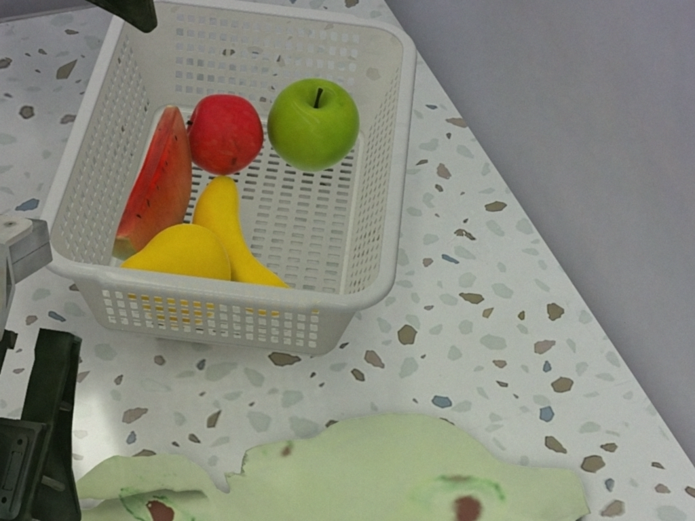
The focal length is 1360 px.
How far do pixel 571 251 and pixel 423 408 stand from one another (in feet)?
0.700

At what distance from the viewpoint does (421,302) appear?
43.88 inches

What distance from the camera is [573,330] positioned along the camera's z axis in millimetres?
1106

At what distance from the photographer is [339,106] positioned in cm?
115.5

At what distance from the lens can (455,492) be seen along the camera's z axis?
0.983m

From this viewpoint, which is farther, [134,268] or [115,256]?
[115,256]

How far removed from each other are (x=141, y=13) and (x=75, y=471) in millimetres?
363

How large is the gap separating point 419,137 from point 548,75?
0.548 ft

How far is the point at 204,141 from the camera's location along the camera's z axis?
3.749 feet

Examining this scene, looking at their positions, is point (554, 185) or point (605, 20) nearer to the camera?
point (605, 20)

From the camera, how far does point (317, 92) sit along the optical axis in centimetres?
115.5

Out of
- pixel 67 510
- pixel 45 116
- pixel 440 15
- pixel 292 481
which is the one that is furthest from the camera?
pixel 440 15

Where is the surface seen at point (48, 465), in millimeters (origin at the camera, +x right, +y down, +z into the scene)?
(-160, 110, 729)

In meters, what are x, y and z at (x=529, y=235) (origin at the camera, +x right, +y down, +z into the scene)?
(0.158, -0.022, 1.178)

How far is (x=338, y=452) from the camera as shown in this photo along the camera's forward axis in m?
0.997

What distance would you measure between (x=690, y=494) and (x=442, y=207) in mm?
337

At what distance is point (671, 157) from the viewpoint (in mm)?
976
